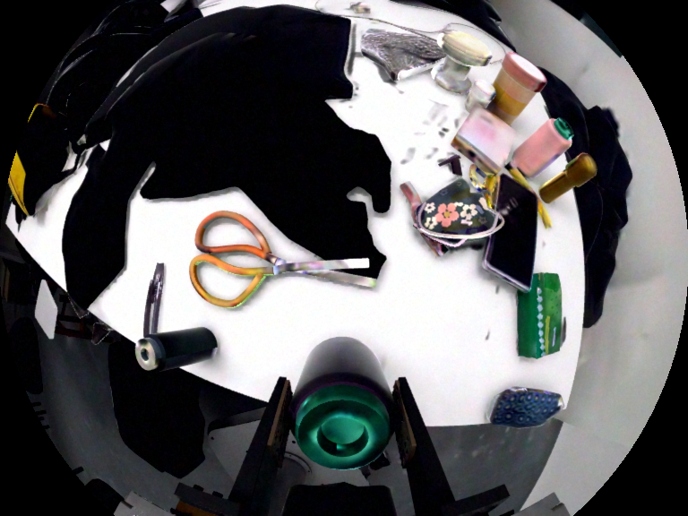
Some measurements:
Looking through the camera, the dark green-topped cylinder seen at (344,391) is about 0.092 meters away.
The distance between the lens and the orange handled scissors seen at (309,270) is 0.241 meters.
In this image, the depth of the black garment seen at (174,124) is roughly 0.285 meters.
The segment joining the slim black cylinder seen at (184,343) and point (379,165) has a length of 0.284 meters.
